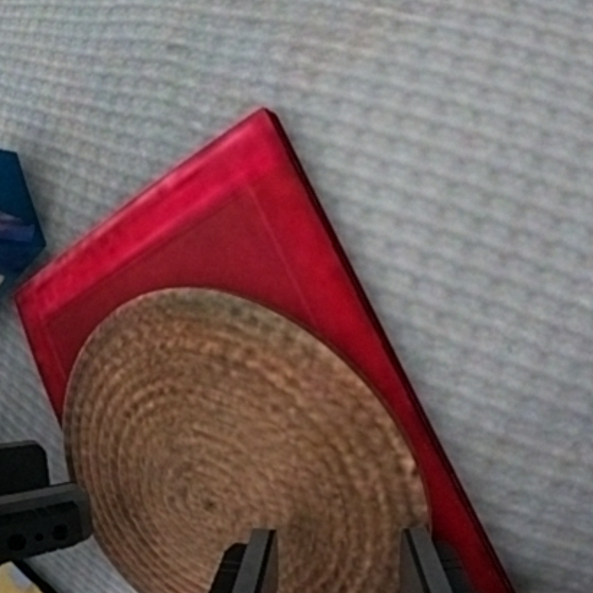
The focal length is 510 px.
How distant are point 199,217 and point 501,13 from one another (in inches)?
4.85

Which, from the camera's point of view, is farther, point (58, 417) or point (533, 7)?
point (58, 417)

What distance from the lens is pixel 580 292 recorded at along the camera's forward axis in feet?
0.44

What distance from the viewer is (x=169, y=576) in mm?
191

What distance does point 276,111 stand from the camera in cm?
16.8

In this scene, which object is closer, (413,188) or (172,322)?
(413,188)

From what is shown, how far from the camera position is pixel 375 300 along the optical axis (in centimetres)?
16.0

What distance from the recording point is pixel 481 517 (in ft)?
0.50

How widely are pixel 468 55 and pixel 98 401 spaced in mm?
187

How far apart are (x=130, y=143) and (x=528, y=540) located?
0.694ft

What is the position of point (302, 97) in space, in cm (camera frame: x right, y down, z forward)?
(0.2, -6.8, 16.4)

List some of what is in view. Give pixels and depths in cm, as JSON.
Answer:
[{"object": "red booklet", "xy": [162, 240], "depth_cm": 18.0}]

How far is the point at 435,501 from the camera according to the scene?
149 millimetres

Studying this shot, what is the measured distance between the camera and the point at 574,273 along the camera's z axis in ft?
0.44

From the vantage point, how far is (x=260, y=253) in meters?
0.17

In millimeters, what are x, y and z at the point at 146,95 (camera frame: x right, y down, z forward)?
(-63, -80, 190)

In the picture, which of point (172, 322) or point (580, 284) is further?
point (172, 322)

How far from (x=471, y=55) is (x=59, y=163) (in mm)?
183
